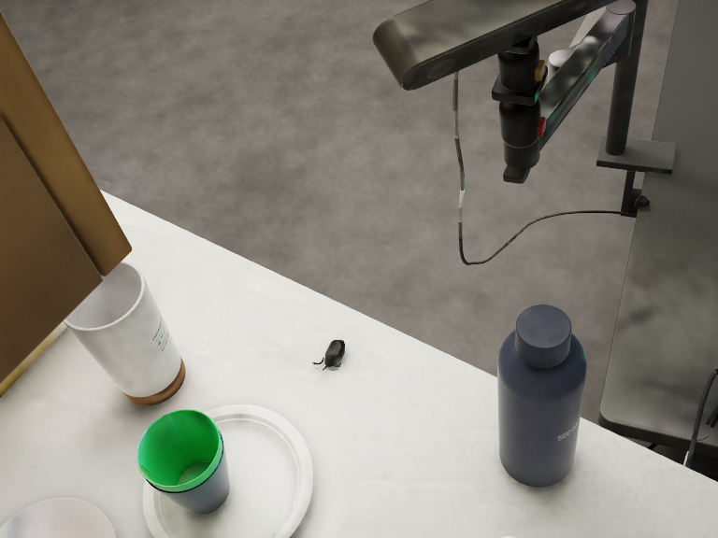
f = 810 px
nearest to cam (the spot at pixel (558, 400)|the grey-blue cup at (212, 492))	spot at pixel (558, 400)
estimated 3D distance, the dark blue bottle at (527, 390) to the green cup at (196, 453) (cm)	35
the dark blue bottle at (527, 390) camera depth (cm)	65
